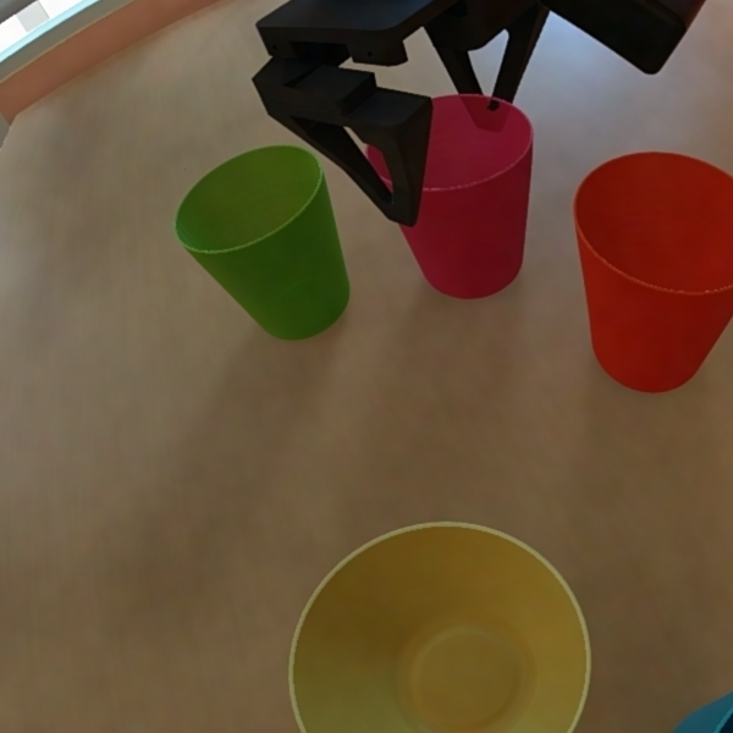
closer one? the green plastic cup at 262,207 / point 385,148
point 385,148
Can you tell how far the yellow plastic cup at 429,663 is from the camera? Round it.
about 20 centimetres
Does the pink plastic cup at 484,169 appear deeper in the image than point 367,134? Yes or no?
yes
